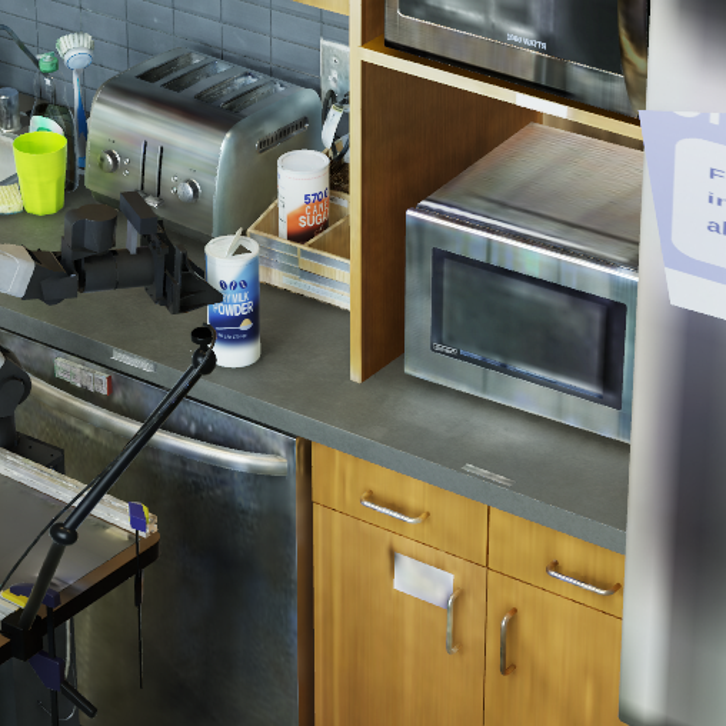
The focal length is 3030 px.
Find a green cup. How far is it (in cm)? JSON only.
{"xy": [42, 146], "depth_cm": 484.1}
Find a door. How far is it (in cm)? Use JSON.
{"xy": [415, 719], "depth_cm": 442.1}
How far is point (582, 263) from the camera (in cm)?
405.4
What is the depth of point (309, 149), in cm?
472.7
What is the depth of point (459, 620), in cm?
427.8
